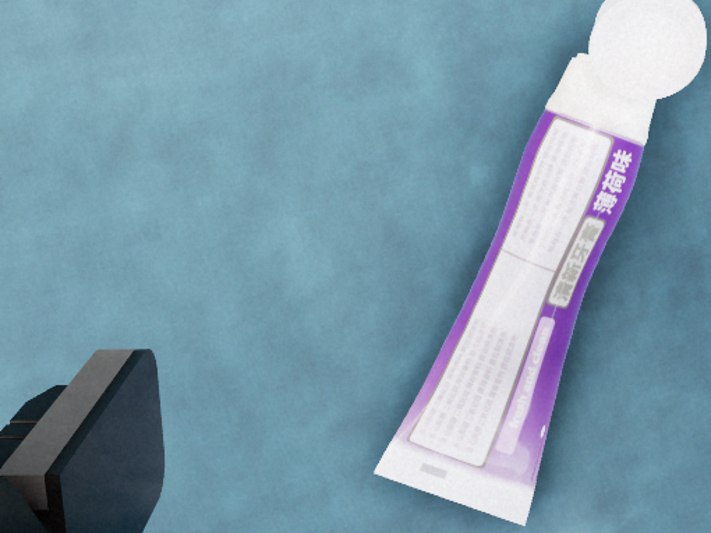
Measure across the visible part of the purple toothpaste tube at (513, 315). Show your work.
Physical span ≈ 13.0 cm
Edge pixels: (449, 499), (582, 120)
Span in the image = √((582 - 449)² + (499 - 120)²) = 402 px
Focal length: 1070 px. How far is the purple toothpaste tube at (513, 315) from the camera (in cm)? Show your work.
Depth = focal length · physical span / span in the image = 1070 · 13.0 / 402 = 34.6 cm
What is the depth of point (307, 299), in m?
0.353
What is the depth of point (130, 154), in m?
0.345
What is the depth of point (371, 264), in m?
0.353
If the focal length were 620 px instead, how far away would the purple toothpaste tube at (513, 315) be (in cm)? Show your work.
Depth = focal length · physical span / span in the image = 620 · 13.0 / 402 = 20.0 cm
